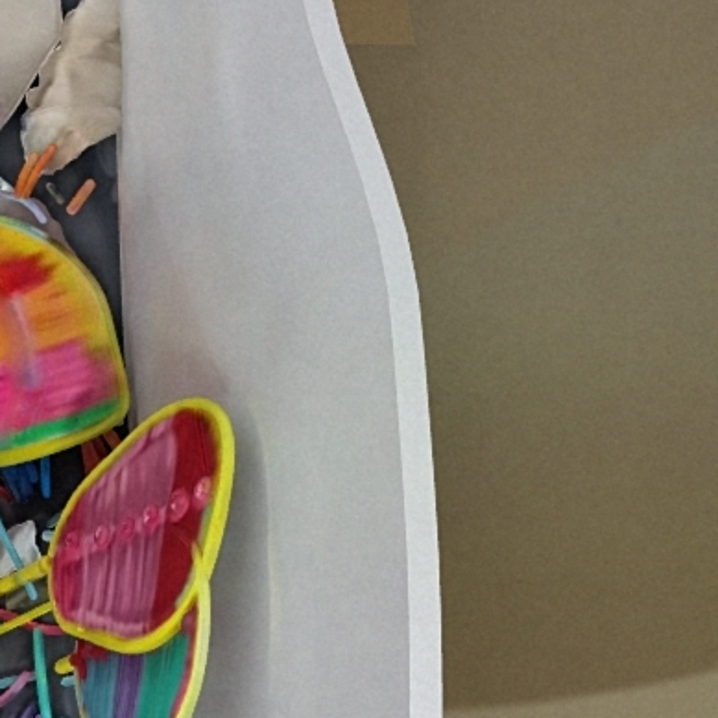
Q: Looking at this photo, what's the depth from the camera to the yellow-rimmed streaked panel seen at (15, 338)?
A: 102.8 centimetres.
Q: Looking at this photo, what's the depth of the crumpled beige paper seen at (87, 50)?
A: 113.4 centimetres.
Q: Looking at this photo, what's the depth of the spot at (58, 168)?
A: 111.9 centimetres.
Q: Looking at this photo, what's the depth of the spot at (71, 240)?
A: 111.2 centimetres.
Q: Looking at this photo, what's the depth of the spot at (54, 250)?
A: 106.4 centimetres.
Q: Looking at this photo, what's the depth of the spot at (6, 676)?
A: 100.4 centimetres.
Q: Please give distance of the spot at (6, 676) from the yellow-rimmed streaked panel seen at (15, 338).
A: 23.6 centimetres.
